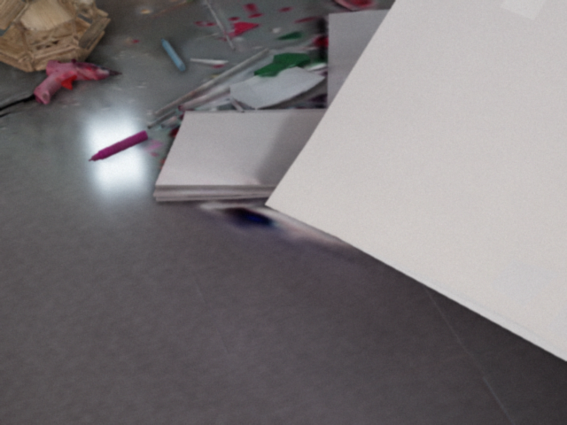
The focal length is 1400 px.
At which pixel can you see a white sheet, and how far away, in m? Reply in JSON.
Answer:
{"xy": [303, 81], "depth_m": 2.355}

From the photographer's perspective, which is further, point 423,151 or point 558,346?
point 423,151

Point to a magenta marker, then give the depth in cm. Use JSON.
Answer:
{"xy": [136, 138], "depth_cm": 224.8}

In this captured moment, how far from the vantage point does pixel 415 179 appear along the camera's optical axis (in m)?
2.006

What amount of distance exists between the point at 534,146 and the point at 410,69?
0.222m

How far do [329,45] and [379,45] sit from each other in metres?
0.404

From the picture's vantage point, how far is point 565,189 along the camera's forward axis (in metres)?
1.891

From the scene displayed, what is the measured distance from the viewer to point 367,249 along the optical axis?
79.08 inches

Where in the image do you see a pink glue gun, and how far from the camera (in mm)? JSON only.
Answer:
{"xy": [88, 71], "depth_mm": 2407}

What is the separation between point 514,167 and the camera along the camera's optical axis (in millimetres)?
1937

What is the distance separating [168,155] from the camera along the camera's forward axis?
2196 mm

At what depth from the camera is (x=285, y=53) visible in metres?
2.424

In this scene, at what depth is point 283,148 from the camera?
218.7 cm

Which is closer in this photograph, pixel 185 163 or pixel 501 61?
pixel 501 61

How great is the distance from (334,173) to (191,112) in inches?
13.76

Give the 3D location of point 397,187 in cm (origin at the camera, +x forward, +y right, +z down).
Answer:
(201.6, 16.4, -3.6)

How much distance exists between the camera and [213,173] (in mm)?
2149

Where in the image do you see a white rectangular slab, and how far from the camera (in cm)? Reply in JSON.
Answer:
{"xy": [209, 190], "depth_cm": 212.9}

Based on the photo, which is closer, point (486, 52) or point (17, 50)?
point (486, 52)

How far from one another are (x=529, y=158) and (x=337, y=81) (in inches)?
20.27

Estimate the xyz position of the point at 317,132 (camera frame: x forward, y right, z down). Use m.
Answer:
(2.086, 0.051, -0.119)
